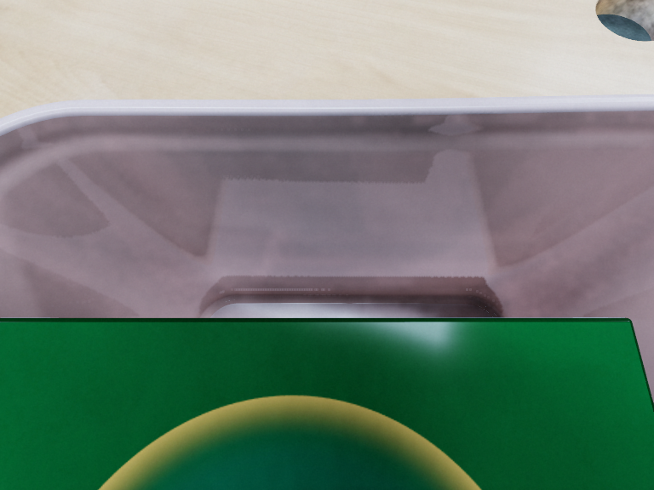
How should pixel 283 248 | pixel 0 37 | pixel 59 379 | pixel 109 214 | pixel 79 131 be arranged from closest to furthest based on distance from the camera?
pixel 59 379, pixel 79 131, pixel 109 214, pixel 283 248, pixel 0 37

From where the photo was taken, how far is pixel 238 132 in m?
0.069

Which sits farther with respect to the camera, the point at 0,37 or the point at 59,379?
the point at 0,37

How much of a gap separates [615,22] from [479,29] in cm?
121.9

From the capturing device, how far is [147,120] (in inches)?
2.62

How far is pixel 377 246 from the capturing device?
0.118 metres

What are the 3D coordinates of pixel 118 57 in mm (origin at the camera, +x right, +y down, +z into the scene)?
(-136, -123, 241)

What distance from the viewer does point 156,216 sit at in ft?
0.328

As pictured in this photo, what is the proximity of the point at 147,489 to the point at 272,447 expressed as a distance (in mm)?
14

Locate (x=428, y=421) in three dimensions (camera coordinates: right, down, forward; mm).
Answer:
(11, 20, 41)

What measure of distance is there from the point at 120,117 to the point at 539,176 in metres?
0.086

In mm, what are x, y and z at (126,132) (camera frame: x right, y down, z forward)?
(-38, -21, 70)

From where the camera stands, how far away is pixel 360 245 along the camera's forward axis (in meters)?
0.117

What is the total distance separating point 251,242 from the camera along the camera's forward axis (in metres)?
0.116

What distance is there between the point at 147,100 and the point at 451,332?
0.063 metres

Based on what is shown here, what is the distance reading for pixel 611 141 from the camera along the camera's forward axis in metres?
0.071

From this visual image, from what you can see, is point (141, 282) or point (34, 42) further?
point (34, 42)

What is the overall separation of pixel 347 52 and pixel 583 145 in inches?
7.89

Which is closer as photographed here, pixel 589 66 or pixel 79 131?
pixel 79 131

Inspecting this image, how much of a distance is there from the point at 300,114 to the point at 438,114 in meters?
0.024

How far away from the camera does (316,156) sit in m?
0.075

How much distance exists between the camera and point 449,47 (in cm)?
23.8

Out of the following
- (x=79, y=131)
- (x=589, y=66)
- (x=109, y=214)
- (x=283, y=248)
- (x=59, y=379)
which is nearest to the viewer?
(x=59, y=379)
